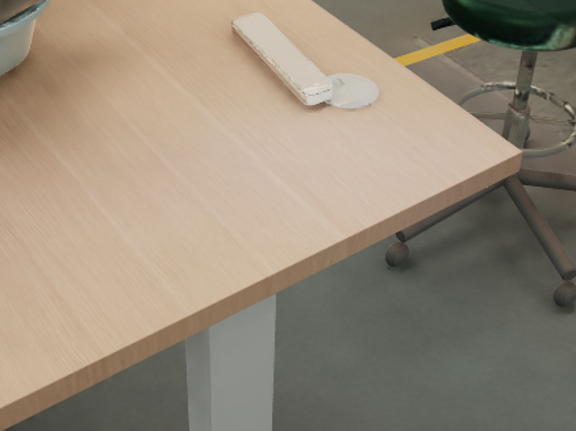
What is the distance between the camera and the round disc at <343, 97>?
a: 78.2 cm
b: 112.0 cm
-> b
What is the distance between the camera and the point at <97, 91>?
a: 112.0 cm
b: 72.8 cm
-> a
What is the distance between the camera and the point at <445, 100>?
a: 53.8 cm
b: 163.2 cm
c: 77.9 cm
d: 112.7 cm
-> d
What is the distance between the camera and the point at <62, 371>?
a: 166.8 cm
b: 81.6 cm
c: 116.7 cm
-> b
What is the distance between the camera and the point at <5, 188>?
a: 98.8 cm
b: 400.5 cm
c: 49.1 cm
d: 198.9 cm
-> a
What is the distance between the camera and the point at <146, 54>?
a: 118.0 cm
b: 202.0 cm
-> a
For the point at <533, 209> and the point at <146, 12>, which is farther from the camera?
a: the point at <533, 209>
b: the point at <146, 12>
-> a
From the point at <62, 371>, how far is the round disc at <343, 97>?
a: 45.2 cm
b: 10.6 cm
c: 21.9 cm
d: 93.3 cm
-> a
